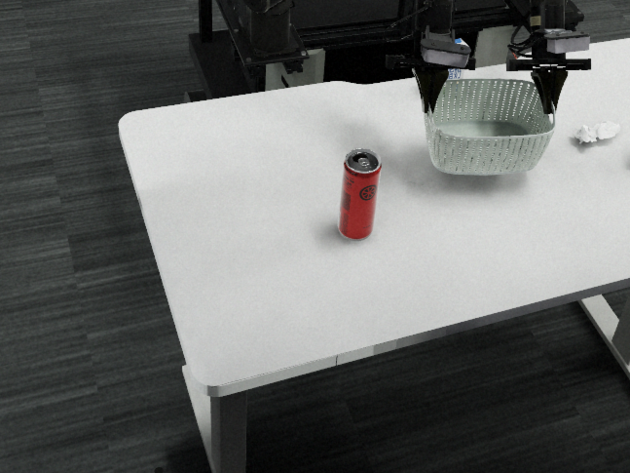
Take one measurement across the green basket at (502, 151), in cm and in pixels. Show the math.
Real size ~ 21.8 cm
Edges: (425, 126), (555, 126)
Size in pixels = 555 - 425 = 130 px
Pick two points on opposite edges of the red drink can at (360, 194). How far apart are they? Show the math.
Real size ~ 5.7 cm
Edges: (340, 192), (377, 197)
Size in pixels = sqrt((377 - 340)**2 + (197 - 192)**2) = 37 px
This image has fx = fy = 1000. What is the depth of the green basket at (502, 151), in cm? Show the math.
Depth = focal length * real size / size in pixels = 1000 * 21.8 / 130 = 167.7 cm
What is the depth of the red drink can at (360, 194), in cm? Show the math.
Depth = focal length * real size / size in pixels = 1000 * 5.7 / 37 = 154.1 cm
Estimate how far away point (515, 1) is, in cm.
212.2
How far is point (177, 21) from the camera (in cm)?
321.3
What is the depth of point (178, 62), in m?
3.05
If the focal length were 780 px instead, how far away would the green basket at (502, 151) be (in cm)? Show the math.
Depth = focal length * real size / size in pixels = 780 * 21.8 / 130 = 130.8 cm
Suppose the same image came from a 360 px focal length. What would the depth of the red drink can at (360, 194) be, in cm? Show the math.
Depth = focal length * real size / size in pixels = 360 * 5.7 / 37 = 55.5 cm
